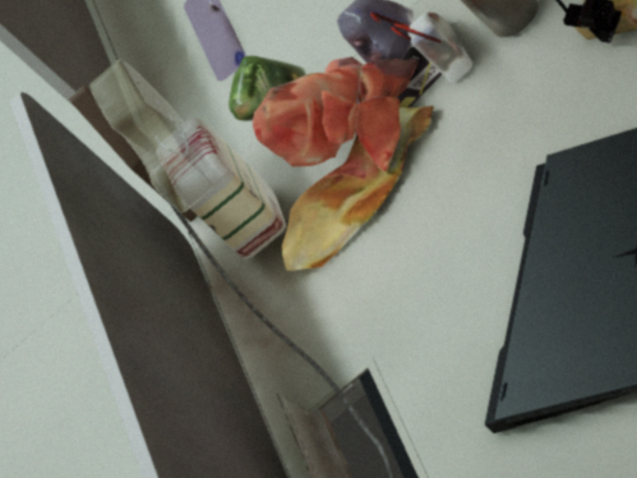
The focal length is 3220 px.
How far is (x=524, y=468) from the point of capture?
10.962 feet

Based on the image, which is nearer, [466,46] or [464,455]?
[464,455]

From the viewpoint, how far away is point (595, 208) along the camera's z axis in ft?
11.381

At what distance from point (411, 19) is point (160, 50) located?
0.527 metres

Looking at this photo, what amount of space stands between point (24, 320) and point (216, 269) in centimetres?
33.3

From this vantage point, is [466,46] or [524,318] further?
[466,46]

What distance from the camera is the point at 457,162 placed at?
3726mm

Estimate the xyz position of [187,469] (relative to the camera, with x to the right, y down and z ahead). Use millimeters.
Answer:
(-132, 232, 3247)

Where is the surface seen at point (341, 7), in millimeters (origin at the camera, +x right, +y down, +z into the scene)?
(29, -293, 4078)

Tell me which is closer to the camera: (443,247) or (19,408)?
(443,247)

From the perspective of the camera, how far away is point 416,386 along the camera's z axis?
3.533m

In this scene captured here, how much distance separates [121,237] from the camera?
368.8 centimetres

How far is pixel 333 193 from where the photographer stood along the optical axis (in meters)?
3.793

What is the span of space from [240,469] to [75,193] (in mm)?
425

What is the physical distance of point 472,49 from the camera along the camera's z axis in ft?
12.598

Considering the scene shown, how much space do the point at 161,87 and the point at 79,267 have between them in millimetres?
818

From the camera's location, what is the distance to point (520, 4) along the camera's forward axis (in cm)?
377.6
